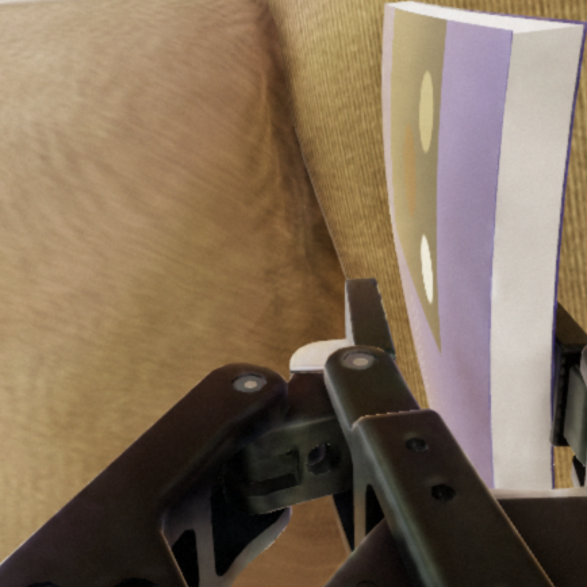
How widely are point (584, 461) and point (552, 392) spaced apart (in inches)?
0.52

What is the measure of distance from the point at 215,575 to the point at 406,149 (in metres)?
0.141

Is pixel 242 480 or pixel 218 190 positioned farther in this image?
pixel 218 190

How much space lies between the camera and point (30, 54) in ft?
1.012

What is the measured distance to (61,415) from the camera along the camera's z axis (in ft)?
1.138

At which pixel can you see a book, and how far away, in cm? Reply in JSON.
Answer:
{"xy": [501, 84], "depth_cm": 11.1}

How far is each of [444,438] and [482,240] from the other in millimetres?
47

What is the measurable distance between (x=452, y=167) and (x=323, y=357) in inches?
1.94

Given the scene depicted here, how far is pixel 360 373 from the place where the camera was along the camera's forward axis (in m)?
0.115

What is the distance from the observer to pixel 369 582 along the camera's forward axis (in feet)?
0.260

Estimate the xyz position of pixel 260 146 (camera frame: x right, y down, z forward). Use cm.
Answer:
(-1.8, -8.2, 38.3)

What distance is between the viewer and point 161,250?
35.6 cm

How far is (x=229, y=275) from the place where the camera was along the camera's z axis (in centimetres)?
38.7

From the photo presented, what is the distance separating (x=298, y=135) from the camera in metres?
0.398

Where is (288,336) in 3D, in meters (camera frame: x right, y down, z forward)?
(-0.003, 0.025, 0.420)

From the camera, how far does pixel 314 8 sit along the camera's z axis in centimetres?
34.3

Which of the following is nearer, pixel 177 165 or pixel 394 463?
pixel 394 463

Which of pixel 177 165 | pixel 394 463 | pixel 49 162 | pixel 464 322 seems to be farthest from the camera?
pixel 177 165
